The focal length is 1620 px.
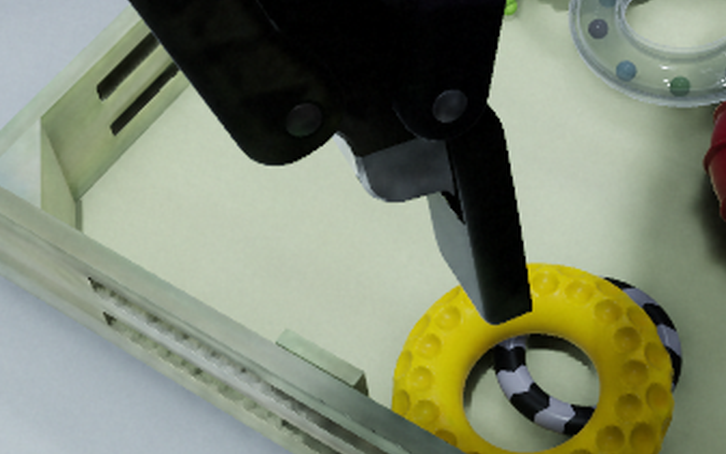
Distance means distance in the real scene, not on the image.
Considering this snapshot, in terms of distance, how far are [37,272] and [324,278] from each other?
0.325ft

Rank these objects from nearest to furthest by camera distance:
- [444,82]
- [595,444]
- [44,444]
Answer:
[444,82]
[595,444]
[44,444]

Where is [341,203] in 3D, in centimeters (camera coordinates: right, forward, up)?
(-0.8, 58.5, 0.9)

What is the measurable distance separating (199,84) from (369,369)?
362mm

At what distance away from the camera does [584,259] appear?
0.559 metres

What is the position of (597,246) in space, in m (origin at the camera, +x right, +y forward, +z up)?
(0.081, 0.562, -0.007)

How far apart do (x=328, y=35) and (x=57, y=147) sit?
1.278ft

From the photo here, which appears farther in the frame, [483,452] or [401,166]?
[483,452]

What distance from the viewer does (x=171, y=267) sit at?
57.6 cm

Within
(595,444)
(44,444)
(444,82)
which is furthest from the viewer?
(44,444)

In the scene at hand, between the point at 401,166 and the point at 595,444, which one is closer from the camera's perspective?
the point at 401,166

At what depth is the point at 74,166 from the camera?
0.588m

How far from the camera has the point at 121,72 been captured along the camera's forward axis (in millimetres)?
594

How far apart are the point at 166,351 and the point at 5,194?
7.5 cm

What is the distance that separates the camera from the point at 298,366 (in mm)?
487

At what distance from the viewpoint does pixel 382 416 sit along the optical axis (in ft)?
1.553

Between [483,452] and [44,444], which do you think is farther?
[44,444]

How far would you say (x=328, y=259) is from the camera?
0.571 m

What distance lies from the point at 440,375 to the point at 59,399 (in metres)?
0.136

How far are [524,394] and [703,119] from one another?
0.450 feet

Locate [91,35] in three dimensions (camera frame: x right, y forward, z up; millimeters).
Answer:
(-110, 656, 78)

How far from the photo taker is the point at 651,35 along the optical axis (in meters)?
0.617

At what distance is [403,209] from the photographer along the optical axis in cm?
58.0
